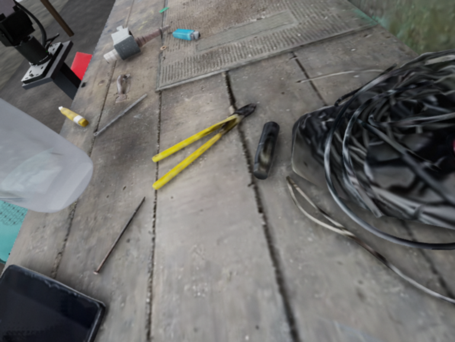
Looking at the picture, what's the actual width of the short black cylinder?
2.3 centimetres
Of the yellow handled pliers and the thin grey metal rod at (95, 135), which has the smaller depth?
the yellow handled pliers
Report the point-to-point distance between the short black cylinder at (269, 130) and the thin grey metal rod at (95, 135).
33.3 centimetres
